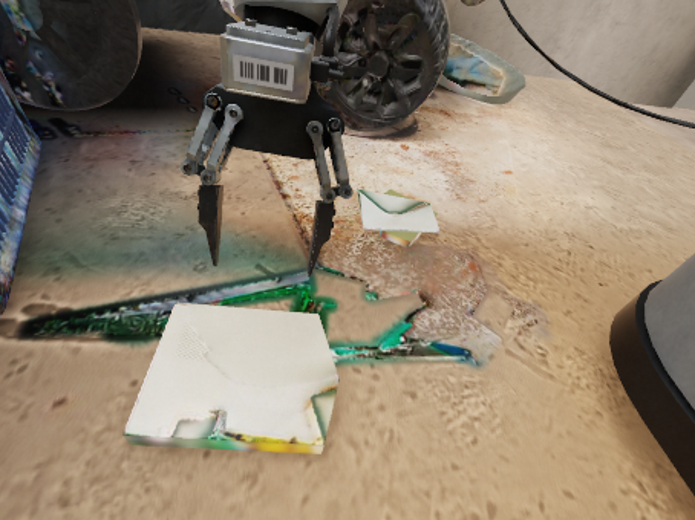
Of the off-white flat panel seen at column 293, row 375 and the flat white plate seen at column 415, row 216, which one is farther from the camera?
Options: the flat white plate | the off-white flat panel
the flat white plate
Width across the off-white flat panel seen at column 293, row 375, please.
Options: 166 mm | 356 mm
166 mm
